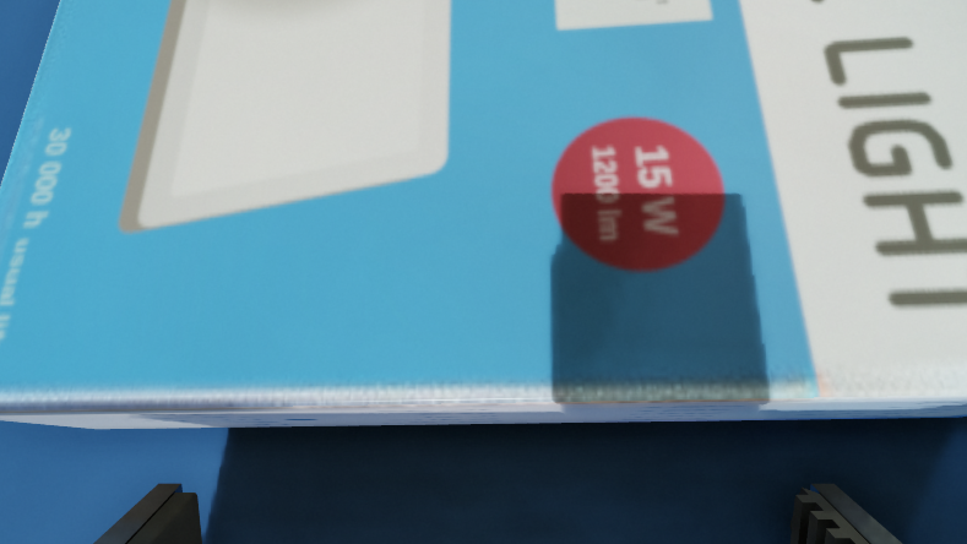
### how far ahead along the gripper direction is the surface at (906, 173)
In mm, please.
About 10 millimeters.

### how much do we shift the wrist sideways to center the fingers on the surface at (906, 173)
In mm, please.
Should be 64 millimeters to the right.

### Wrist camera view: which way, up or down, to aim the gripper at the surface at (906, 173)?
Should be up.

